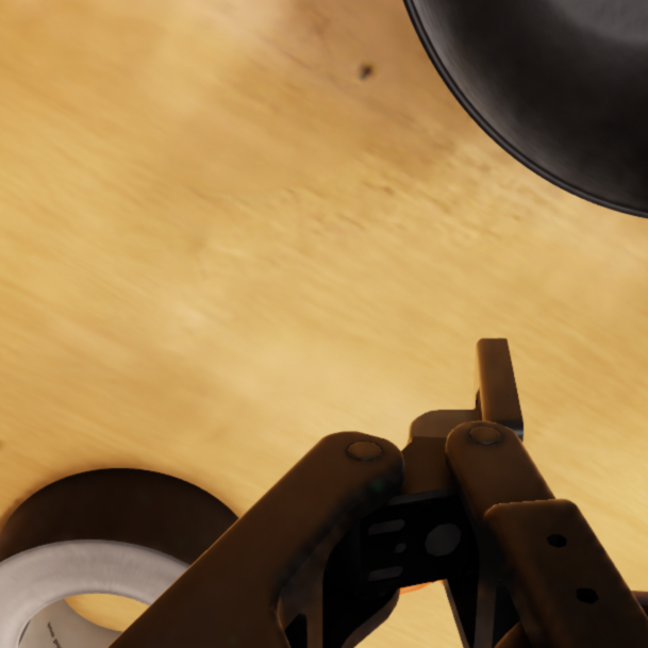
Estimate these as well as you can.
What is the remaining forward travel for the fingers to reach pixel column 600, row 3? Reply in plain English.
The forward distance from the fingertips along the gripper's axis to pixel column 600, row 3 is 0.101 m.
What's the fingertip-to-target distance if the target is pixel column 479, row 92? Reply in plain English.
From the end effector fingertips to pixel column 479, row 92 it is 0.081 m.
up or down, gripper frame, gripper line to pixel column 600, row 3, how far
Reply in plain English.
In the gripper frame, the vertical correction needed to align with pixel column 600, row 3 is 0.076 m up.
By how much, and which way, is pixel column 600, row 3 off to the side of the gripper? Reply in plain English.
To be in line with pixel column 600, row 3, the fingertips should slide 0.016 m right.
